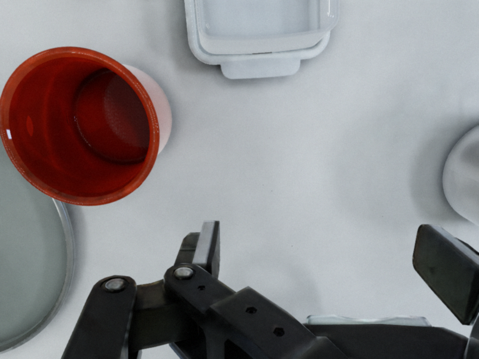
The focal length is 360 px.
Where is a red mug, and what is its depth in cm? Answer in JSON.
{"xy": [78, 120], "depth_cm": 28.3}
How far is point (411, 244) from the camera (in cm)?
31.9
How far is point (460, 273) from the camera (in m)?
0.12
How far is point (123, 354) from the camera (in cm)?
8.2
